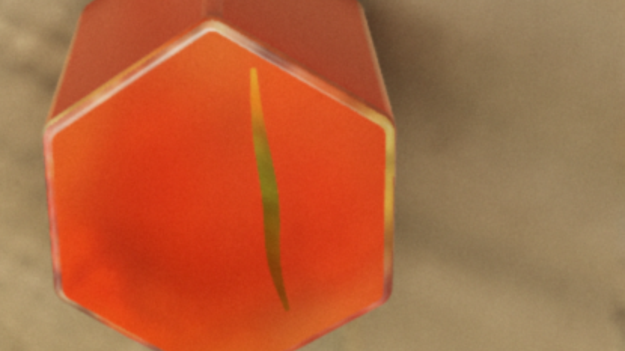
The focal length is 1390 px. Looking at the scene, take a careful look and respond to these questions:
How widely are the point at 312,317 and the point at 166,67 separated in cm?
3.3

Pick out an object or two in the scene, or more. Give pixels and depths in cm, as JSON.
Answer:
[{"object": "red hexagonal block", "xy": [258, 73], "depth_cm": 13.9}]

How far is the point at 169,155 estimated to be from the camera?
0.143m

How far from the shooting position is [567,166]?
0.192m

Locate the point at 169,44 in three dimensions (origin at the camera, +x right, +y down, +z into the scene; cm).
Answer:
(-1.4, -1.3, 13.8)

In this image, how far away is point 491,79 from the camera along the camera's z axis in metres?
0.186

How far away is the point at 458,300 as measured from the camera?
0.656 ft

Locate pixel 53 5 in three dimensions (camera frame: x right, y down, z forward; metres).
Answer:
(-0.034, -0.022, 0.179)

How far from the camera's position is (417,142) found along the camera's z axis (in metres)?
0.190

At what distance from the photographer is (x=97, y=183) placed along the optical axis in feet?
0.471

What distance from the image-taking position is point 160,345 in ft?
0.499

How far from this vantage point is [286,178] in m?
0.144
